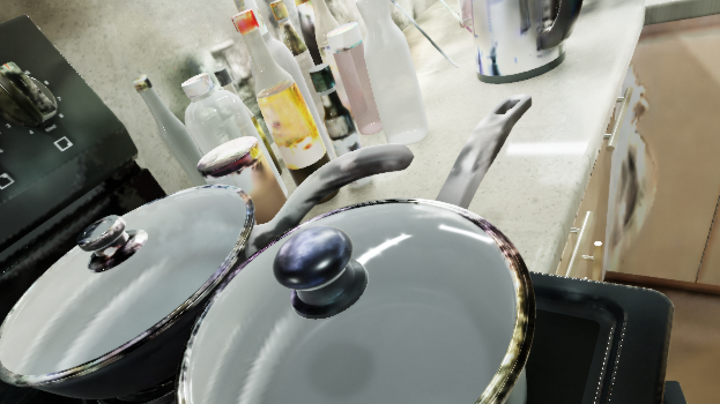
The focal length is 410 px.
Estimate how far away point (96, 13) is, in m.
0.59
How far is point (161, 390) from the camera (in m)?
0.35
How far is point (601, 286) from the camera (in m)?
0.29
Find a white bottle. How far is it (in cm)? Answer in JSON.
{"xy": [398, 77], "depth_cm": 59.8}
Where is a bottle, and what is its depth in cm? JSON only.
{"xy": [302, 163], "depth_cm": 57.5}
